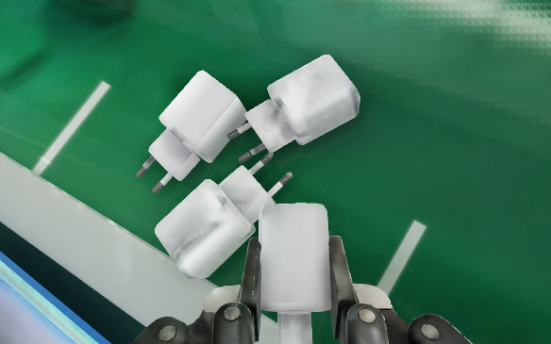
For this image, determine the depth of the white charger located at <301, 290>. 118 mm.
what is distance between the point at <175, 166> and the blue tray located at <94, 340> 103 mm.
Estimate depth: the blue tray located at <94, 340>. 161 mm.
Depth reading at the point at <239, 245>? 184 mm.
So how far away from us is the point at <431, 334> in this picture? 86 mm.
